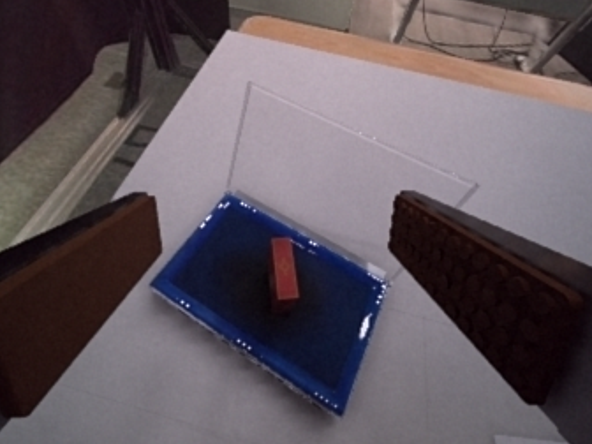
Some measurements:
**Question:** Can you tell how far the small red box at (279, 263) is from the camera (cm)? Use a full sentence.
**Answer:** As far as I can tell, the small red box at (279, 263) is 14.0 centimetres from the camera.

**Question:** Can you tell how far pixel (302, 279) is from the camera (cm)? Use a full sentence.
**Answer:** As far as I can tell, pixel (302, 279) is 18.3 centimetres from the camera.

**Question:** Can you tell how far pixel (229, 291) is from the camera (cm)? Use a full sentence.
**Answer:** As far as I can tell, pixel (229, 291) is 17.2 centimetres from the camera.

**Question:** Can you tell how far pixel (238, 41) is from the camera (cm)? Use a full sentence.
**Answer:** As far as I can tell, pixel (238, 41) is 32.3 centimetres from the camera.

**Question:** Can you tell how far pixel (344, 443) is from the camera (cm)? Use a full sentence.
**Answer:** As far as I can tell, pixel (344, 443) is 16.4 centimetres from the camera.

**Question:** Can you tell how far pixel (120, 291) is from the camera (cm)? Use a full sentence.
**Answer:** As far as I can tell, pixel (120, 291) is 6.3 centimetres from the camera.

